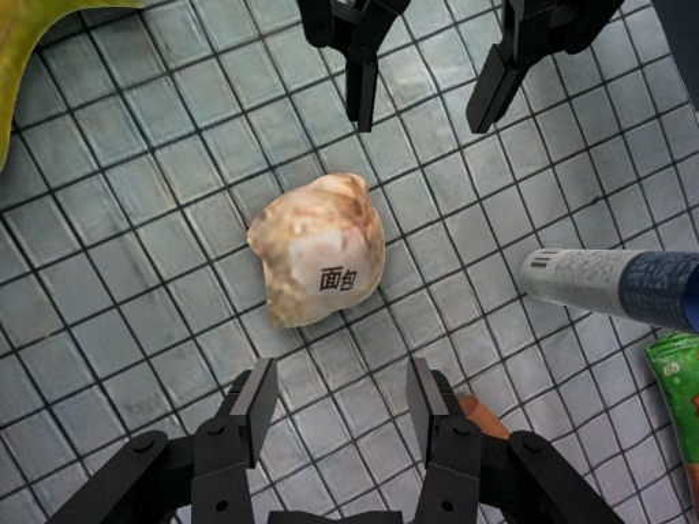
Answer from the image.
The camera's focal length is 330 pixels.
From where the picture was taken, the tall cylindrical bottle located at (630,279) is about 19.7 cm away.
The camera is separated from the bread located at (303,281) by 24.1 cm.
Along the camera's viewing axis, the spot at (11,501) is 24.7 cm out.
The distance between the camera and the spot at (571,416) comes out to 31.1 cm.
The spot at (195,449) and the spot at (306,288) differ in depth, and the closer of them is the spot at (195,449).
The spot at (153,240) appears at a camera distance of 25.4 cm.
The spot at (159,370) sits 26.0 cm from the camera.
